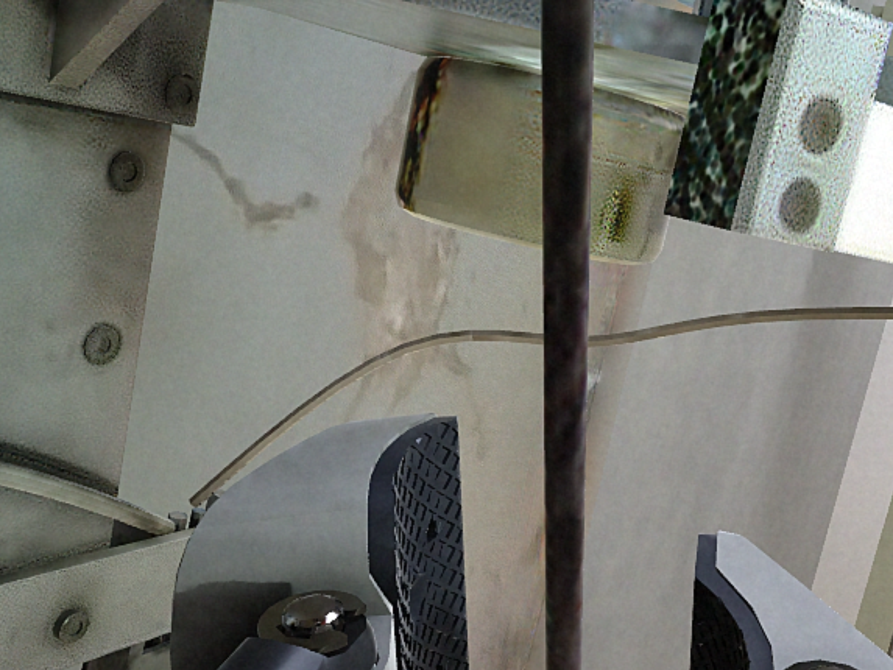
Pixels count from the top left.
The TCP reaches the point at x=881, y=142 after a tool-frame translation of 5.9cm to the right, 5.0cm up and 8.2cm forward.
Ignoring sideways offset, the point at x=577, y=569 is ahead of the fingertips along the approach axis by 0.9cm.
